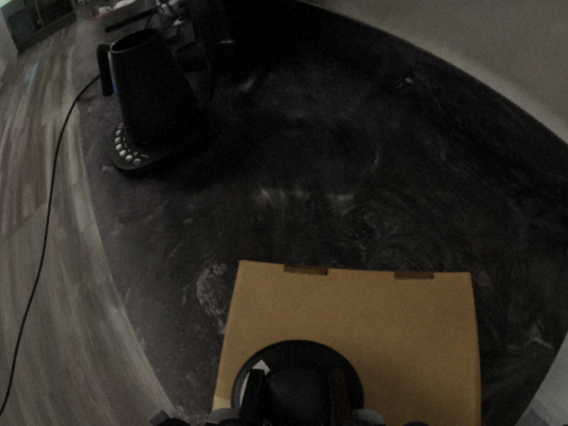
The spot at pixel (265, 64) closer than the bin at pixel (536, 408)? No.
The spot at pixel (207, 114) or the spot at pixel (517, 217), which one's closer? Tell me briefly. That would be the spot at pixel (517, 217).
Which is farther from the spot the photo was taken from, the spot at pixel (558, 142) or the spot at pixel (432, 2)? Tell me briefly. It would be the spot at pixel (432, 2).
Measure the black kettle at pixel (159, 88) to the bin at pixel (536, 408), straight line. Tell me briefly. It's about 80.8 cm.
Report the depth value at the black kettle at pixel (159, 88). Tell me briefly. Approximately 35.9 cm.
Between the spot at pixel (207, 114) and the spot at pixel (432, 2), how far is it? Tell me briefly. Approximately 43.6 cm.
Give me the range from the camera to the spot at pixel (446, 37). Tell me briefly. Roughly 38.5 cm from the viewpoint.
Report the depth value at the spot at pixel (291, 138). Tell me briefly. 45.5 cm, roughly.
